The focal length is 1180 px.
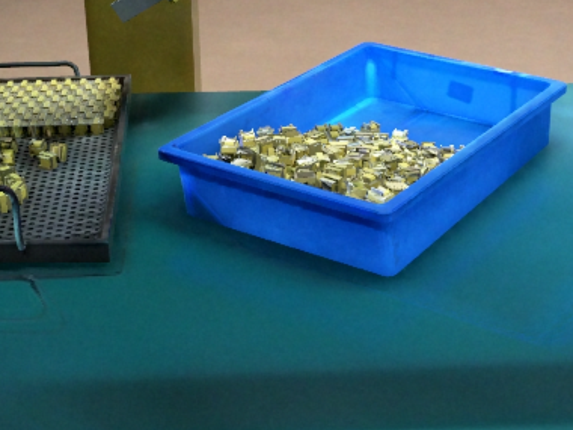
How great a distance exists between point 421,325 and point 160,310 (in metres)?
0.207

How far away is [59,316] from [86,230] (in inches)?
5.36

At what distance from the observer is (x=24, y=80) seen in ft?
4.450

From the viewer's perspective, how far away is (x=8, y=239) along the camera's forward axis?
1.036m

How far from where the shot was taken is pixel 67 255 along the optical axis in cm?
100.4

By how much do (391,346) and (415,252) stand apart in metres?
0.142

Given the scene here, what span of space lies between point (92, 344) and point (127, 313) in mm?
50

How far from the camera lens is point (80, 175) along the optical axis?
115.5 centimetres

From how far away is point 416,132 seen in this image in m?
1.254

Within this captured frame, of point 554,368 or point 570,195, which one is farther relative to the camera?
point 570,195

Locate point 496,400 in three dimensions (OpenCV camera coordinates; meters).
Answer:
(0.148, 0.130, 0.827)

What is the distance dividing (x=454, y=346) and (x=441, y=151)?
1.096ft

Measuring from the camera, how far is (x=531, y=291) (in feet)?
3.151

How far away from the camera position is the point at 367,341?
895 millimetres

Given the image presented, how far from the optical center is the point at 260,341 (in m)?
0.896

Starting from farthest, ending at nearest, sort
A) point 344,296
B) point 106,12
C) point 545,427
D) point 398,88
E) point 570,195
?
1. point 106,12
2. point 398,88
3. point 570,195
4. point 344,296
5. point 545,427

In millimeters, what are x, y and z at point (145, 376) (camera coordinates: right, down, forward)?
(-103, 117, 855)

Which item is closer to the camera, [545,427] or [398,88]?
[545,427]

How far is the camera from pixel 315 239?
1.011 m

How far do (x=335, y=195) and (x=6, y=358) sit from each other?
11.63 inches

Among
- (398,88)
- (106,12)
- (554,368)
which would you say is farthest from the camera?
(106,12)

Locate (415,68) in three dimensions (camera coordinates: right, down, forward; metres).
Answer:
(0.142, -0.161, 1.296)

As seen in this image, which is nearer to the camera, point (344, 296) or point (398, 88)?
point (344, 296)
